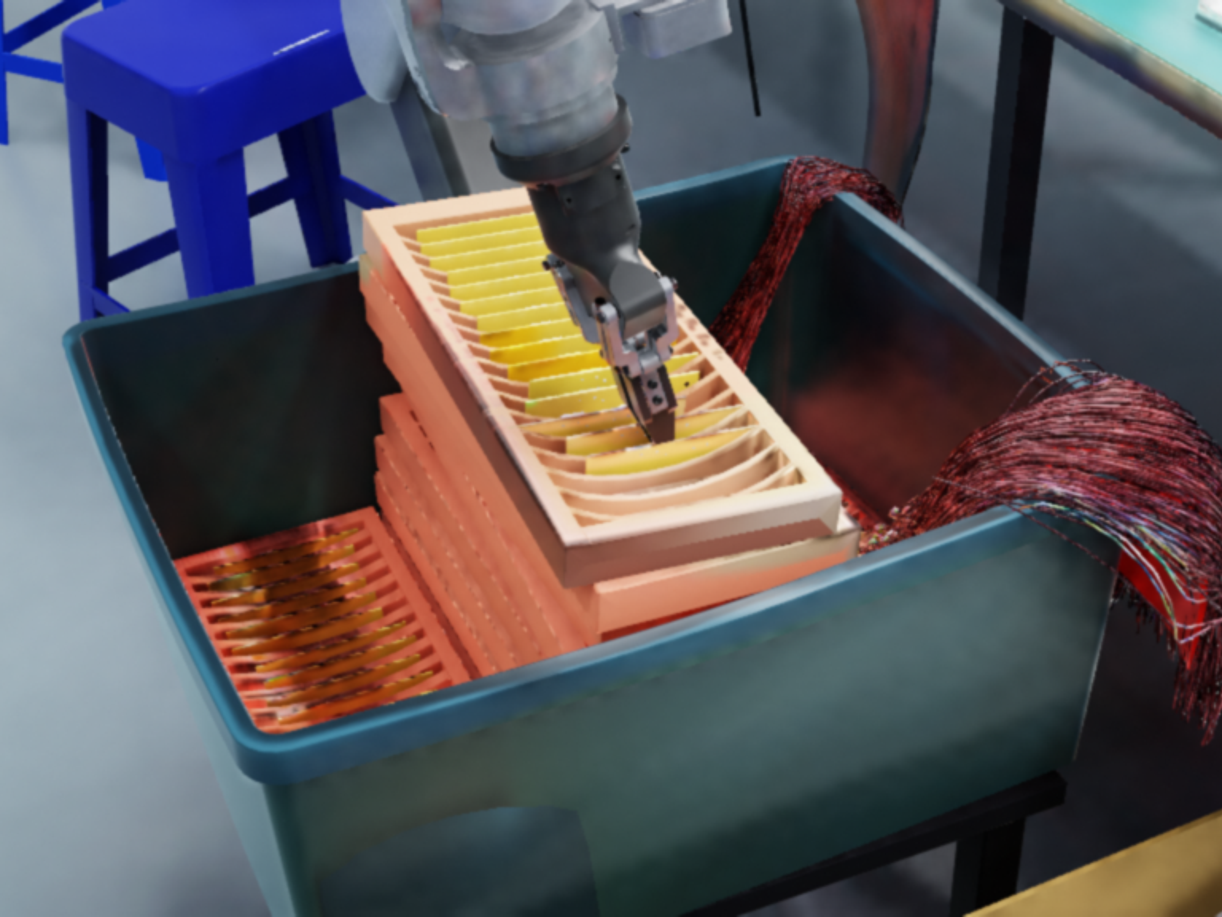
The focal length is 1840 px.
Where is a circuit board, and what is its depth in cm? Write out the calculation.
Position in the image: (613, 459)
Edge pixels: (585, 469), (733, 440)
Size in the image = sqrt((733 - 585)**2 + (469 - 440)**2) = 151 px
Actual size ~ 8.5 cm
Distance from the camera = focal length * actual size / size in the image = 1840 * 8.5 / 151 = 103.6 cm
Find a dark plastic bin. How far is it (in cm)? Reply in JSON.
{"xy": [914, 648], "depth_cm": 100.8}
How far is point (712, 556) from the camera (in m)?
0.935
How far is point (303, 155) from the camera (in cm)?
233.7
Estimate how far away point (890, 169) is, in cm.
131.6
